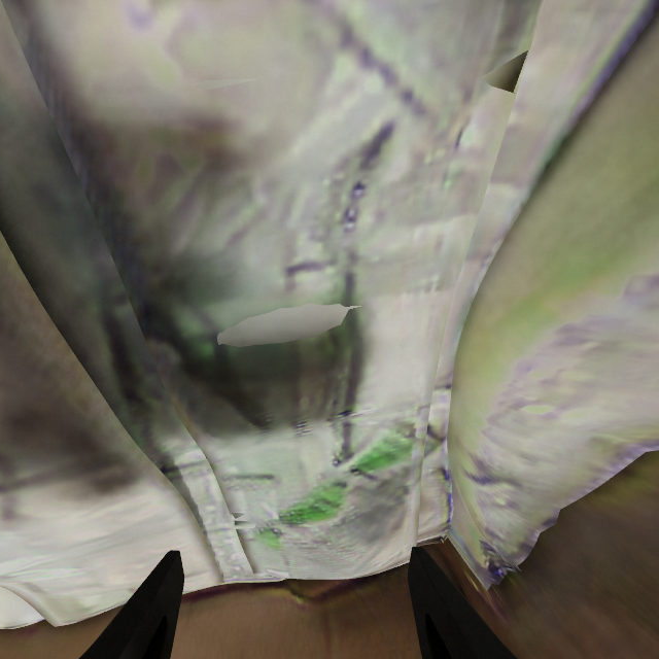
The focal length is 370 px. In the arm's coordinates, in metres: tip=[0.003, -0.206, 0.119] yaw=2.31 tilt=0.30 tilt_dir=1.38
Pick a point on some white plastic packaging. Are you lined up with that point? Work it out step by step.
White plastic packaging: pixel (217, 196)
Where the gripper would land: (268, 401)
Error right in the image ≈ -0.011 m
Error up in the image ≈ 0.089 m
Image right, in the arm's axes = (cos(yaw), sin(yaw)) = (cos(2.31), sin(2.31)) = (-0.674, 0.739)
Image up, in the arm's axes = (-sin(yaw), cos(yaw)) = (-0.739, -0.674)
Move = error right * image right + error up * image up = -0.011 * (-0.674, 0.739) + 0.089 * (-0.739, -0.674) = (-0.058, -0.068) m
Goal = tip + move = (0.003, -0.206) + (-0.058, -0.068) = (-0.055, -0.274) m
Distance to move = sqrt((-0.058)^2 + (-0.068)^2) = 0.089 m
Lined up (within 0.02 m)? 0.089 >= 0.02, so no
